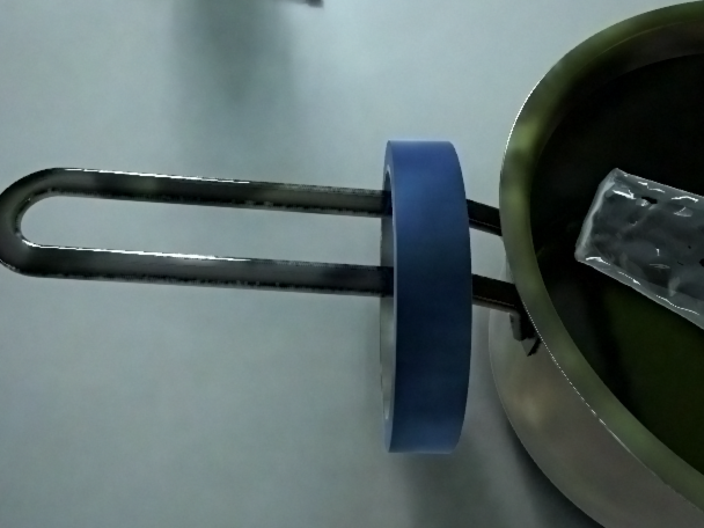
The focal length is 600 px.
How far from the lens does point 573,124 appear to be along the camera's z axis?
0.658 feet

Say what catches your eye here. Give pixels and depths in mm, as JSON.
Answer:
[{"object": "blue round ring", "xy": [411, 169], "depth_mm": 156}]

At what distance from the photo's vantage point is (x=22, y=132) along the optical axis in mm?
317

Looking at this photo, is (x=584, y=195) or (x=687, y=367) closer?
(x=687, y=367)

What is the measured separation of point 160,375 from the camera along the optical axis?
251mm

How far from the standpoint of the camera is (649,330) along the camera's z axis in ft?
0.806

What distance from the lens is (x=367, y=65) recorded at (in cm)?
32.7

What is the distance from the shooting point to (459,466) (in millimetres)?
229

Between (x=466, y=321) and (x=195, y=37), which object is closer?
(x=466, y=321)

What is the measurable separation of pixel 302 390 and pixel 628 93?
0.540 ft

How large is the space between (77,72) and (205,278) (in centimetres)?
25.1

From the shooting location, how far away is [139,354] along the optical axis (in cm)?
25.6

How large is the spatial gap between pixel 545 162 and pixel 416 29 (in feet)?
0.563

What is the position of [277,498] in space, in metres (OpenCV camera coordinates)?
(-0.028, 0.086, 0.227)

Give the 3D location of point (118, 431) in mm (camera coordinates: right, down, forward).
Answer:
(-92, 66, 241)

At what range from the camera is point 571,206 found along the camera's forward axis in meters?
0.265

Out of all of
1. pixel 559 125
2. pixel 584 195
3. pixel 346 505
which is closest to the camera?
pixel 559 125

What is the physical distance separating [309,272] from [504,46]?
236 millimetres
